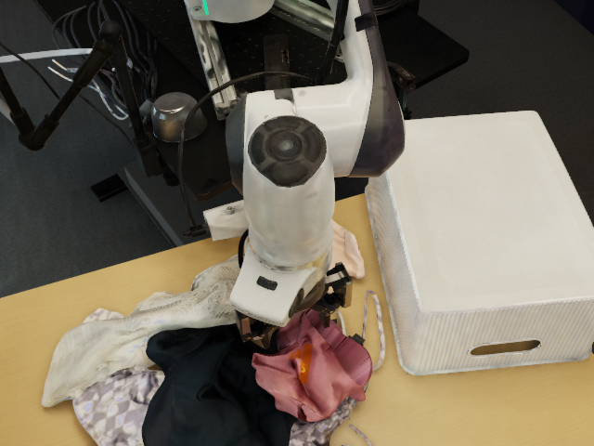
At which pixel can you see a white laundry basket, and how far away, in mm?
(515, 229), 928 mm

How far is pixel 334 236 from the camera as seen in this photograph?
1.071m

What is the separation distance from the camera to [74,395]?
91.0cm

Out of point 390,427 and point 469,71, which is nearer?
point 390,427

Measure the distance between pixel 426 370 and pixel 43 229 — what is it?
1524 mm

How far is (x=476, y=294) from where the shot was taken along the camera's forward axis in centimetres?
85.6

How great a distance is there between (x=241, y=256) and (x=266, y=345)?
0.538 ft

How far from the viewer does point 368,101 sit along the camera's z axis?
643 millimetres

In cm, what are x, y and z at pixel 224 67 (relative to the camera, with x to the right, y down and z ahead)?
(-12.9, -27.5, 114.7)

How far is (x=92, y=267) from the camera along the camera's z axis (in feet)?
6.523

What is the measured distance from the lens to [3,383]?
96.4cm

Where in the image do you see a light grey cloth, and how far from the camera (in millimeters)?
(96,356), 923 millimeters

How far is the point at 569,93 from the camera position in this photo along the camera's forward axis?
242.7 centimetres

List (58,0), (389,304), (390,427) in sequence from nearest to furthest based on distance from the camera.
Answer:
(390,427) → (389,304) → (58,0)

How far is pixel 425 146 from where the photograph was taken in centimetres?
103.4

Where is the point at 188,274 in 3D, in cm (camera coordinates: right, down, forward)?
(-17.9, 8.5, 107.7)

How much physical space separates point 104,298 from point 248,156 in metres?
0.581

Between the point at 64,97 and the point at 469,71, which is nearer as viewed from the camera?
the point at 64,97

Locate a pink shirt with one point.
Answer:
(310, 380)

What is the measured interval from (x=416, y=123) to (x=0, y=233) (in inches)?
60.81
